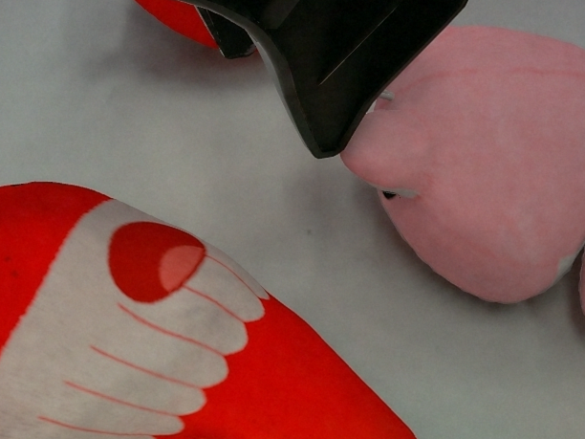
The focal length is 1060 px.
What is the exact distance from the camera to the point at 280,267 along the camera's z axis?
41.9 centimetres

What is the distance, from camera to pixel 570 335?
400mm

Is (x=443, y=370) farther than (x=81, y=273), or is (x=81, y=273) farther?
(x=443, y=370)

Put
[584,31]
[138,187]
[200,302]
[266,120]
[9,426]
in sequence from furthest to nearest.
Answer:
[584,31] → [266,120] → [138,187] → [200,302] → [9,426]

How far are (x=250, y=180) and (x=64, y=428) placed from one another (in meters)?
0.20

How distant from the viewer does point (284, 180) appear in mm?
453

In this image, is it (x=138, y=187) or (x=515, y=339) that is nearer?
(x=515, y=339)

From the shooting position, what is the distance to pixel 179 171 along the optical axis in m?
0.46

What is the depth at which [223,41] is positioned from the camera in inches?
15.03

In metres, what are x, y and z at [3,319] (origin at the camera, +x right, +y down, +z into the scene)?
(-0.075, 0.026, 0.277)

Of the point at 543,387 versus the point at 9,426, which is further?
the point at 543,387

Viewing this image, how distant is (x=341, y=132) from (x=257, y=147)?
119mm

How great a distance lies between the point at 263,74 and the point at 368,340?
162 millimetres

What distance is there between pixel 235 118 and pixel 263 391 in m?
0.20

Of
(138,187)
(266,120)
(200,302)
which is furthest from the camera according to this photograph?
(266,120)

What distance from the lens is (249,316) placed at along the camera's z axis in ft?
1.03

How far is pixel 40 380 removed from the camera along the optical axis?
274 mm

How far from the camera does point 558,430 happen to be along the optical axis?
371mm

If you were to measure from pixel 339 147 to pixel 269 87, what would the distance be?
149 millimetres

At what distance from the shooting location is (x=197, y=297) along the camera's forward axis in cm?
30.5

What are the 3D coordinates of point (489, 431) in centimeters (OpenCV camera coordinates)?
(6.9, 7.4, 37.0)

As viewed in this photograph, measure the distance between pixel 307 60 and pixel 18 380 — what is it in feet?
0.41

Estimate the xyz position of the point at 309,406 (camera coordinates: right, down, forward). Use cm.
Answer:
(0.5, 5.4, 30.5)
